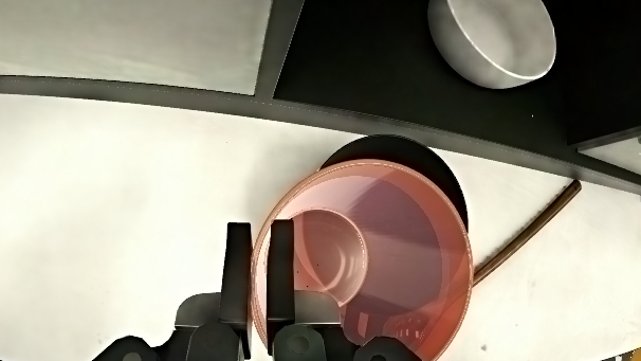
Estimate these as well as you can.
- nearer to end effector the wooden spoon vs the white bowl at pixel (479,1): The white bowl.
